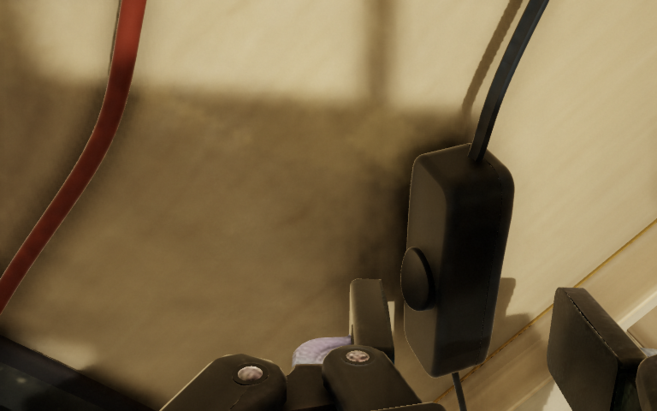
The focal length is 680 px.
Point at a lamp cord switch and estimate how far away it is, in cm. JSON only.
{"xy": [460, 237], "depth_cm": 14.0}
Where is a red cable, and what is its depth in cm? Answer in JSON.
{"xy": [83, 169], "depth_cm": 11.3}
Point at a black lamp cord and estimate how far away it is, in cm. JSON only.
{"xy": [522, 32], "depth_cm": 13.1}
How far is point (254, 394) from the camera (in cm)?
10.7
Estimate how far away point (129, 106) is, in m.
0.12
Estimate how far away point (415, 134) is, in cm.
14.7
